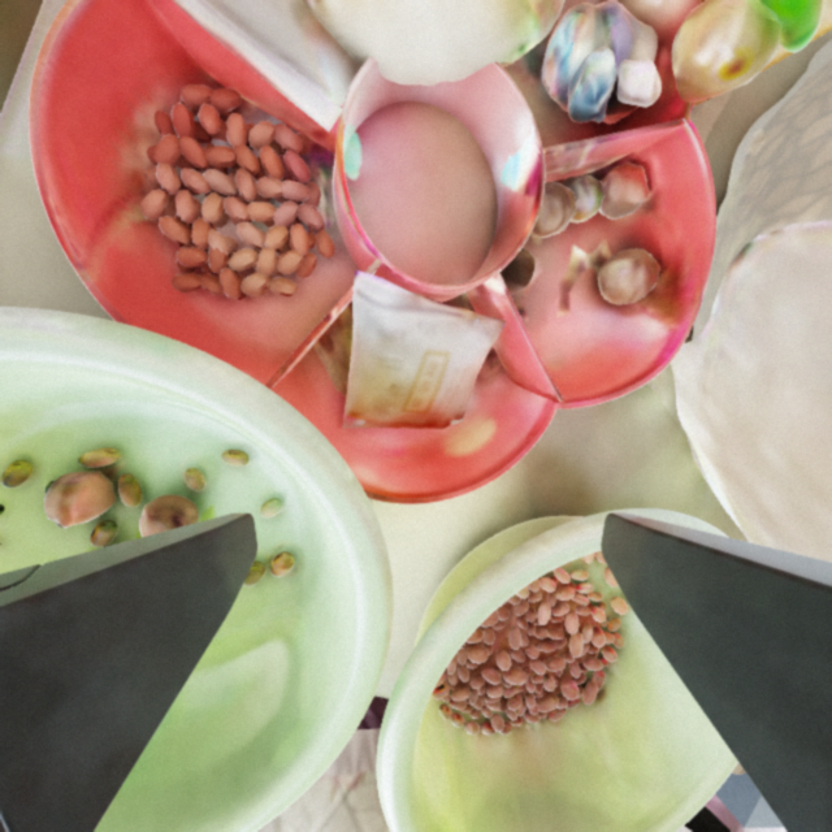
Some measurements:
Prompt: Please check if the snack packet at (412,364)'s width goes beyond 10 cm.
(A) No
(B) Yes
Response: A

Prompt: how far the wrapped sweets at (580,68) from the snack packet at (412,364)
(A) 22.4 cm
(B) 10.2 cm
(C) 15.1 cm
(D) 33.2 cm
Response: C

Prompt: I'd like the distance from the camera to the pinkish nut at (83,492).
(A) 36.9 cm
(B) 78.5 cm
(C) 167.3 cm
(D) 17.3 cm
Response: D

